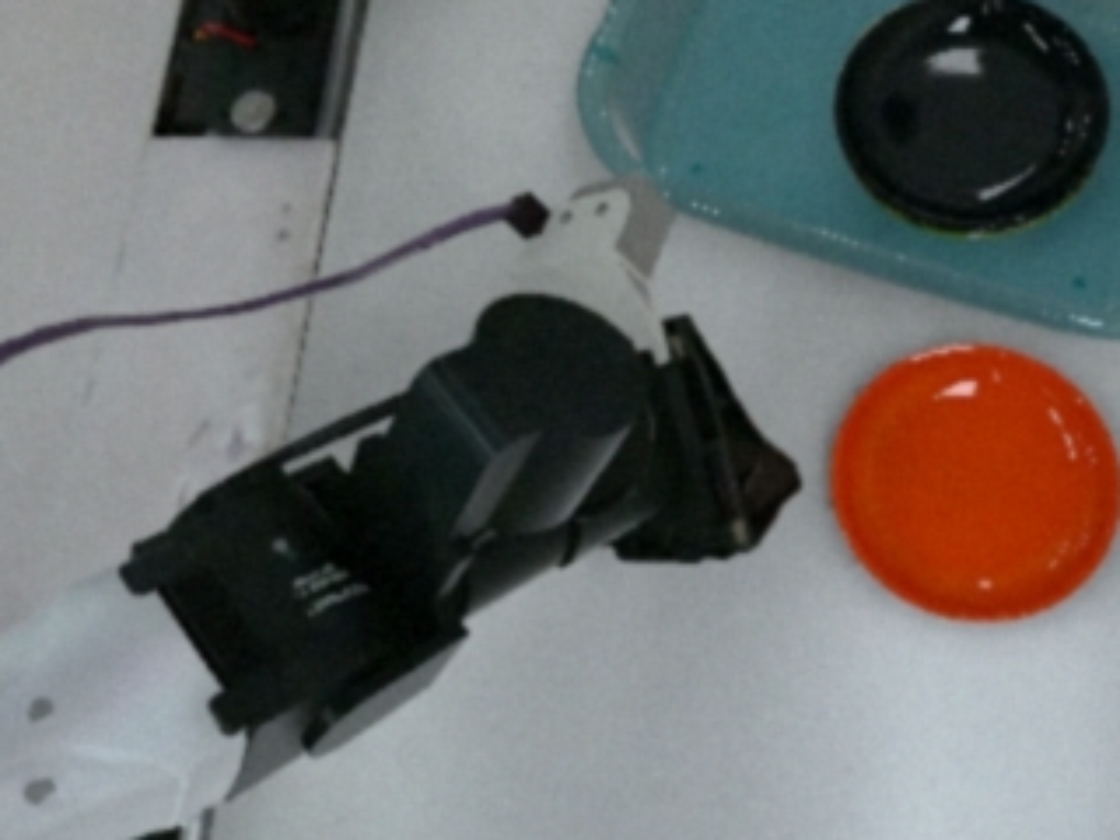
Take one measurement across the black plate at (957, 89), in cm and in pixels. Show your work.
True size ~ 15.0 cm
Edges: (833, 110), (1108, 110)
Size in the image = 1108 - 833 = 275 px
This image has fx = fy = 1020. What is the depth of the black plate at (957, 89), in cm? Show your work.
Distance from the camera = focal length * true size / size in the image = 1020 * 15.0 / 275 = 55.6 cm
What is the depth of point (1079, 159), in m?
0.565
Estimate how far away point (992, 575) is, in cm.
54.9
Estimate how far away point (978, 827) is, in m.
0.525
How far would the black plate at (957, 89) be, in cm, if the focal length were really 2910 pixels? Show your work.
Distance from the camera = focal length * true size / size in the image = 2910 * 15.0 / 275 = 158.7 cm
